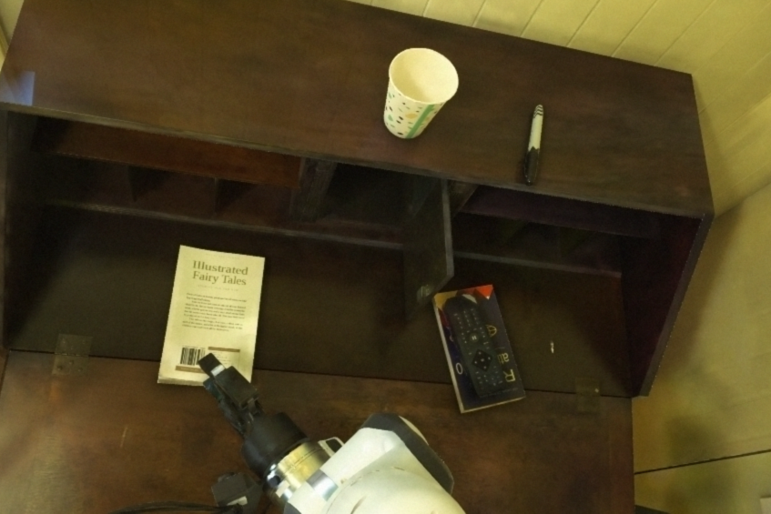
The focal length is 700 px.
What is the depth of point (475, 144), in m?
1.011
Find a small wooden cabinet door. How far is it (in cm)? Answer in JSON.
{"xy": [425, 236], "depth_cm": 106.0}
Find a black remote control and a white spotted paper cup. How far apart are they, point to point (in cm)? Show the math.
Black remote control: pixel (464, 336), depth ≈ 110.3 cm
White spotted paper cup: pixel (426, 88), depth ≈ 97.0 cm
Offset across the image ≈ 36.8 cm
Depth offset = 110.3 − 97.0 = 13.3 cm
Straight-line distance = √(offset across the image² + depth offset²) = √(36.8² + 13.3²) = 39.1 cm
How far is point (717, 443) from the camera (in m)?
1.652
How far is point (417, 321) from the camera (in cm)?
114.9
